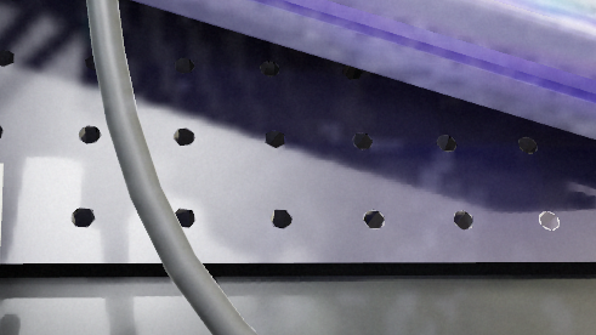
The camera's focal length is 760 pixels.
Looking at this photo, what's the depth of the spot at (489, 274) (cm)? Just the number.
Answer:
21.3
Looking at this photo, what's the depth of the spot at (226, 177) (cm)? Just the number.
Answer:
20.6
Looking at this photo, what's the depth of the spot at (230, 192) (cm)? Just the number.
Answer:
20.4
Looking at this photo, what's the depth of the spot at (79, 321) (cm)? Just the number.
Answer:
18.8
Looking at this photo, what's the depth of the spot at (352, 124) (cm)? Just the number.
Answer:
22.3
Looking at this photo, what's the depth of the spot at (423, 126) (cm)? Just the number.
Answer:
22.6
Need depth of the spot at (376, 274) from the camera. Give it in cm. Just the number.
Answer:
20.7
